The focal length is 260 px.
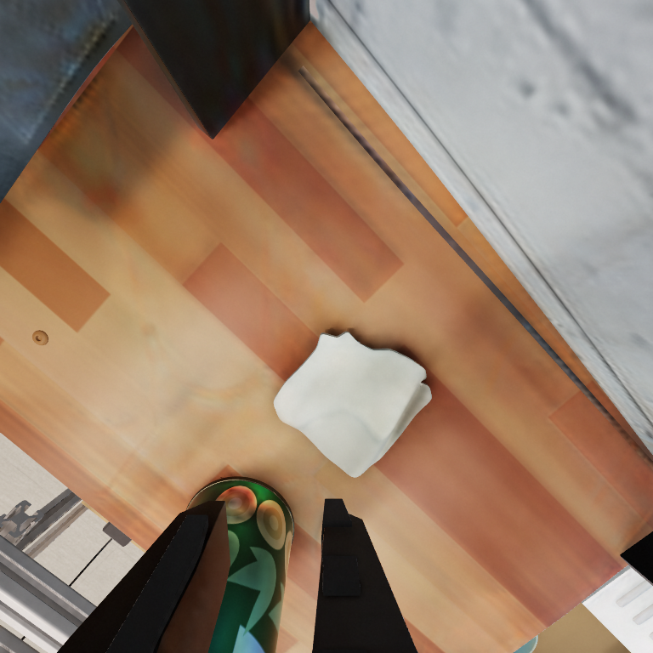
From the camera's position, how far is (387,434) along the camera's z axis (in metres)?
0.134

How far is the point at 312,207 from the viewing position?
12.9 cm

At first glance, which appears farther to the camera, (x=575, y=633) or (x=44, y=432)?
(x=575, y=633)

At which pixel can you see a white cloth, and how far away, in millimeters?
[358,396], 137 millimeters

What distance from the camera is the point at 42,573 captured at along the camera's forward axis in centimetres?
18.5

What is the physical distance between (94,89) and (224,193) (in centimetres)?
7.4

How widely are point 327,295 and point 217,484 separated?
12.3 centimetres

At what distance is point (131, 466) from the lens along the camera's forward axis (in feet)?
0.490

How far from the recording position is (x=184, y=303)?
13.6 cm

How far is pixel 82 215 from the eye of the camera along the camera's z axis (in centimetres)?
13.0

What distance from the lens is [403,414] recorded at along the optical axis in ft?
0.457

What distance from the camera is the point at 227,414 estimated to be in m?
0.145

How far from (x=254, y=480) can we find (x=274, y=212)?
5.75 inches

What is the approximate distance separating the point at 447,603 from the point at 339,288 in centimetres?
20.6

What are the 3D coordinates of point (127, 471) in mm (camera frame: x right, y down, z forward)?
(-115, 84, 150)

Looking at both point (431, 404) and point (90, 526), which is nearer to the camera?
point (431, 404)

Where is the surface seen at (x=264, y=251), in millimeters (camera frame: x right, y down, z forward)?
(-31, -38, 132)

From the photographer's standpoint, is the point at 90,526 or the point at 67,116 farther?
the point at 90,526
